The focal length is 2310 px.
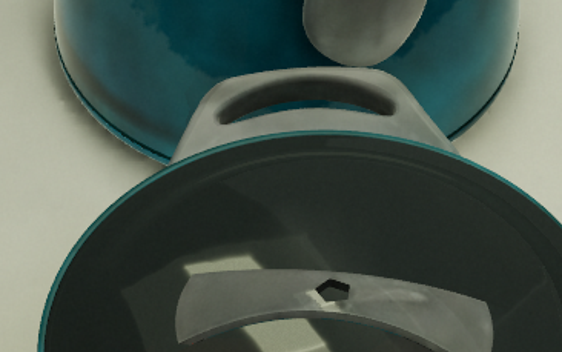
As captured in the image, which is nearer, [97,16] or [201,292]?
[201,292]

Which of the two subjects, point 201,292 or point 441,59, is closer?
point 201,292

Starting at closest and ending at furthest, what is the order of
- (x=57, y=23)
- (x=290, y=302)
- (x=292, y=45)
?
1. (x=290, y=302)
2. (x=292, y=45)
3. (x=57, y=23)

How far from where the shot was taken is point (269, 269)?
44.7cm

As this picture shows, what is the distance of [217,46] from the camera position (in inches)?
22.25

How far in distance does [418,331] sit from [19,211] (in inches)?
6.94

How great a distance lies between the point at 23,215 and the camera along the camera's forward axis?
1.919 feet

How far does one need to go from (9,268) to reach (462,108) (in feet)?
0.403

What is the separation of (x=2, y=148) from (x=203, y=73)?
65mm

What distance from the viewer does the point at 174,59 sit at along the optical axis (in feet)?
1.874

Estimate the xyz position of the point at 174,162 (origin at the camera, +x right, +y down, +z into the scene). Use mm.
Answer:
(-23, -3, 487)

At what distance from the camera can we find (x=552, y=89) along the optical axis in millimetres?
614

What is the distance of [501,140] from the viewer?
1.974ft

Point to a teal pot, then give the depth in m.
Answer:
[244, 96], 0.497 m

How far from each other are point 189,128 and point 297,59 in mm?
78

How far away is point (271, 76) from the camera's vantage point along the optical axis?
499 mm

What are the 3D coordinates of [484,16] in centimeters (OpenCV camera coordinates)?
(5.2, -4.1, 58.7)

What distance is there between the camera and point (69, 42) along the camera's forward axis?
0.601 m
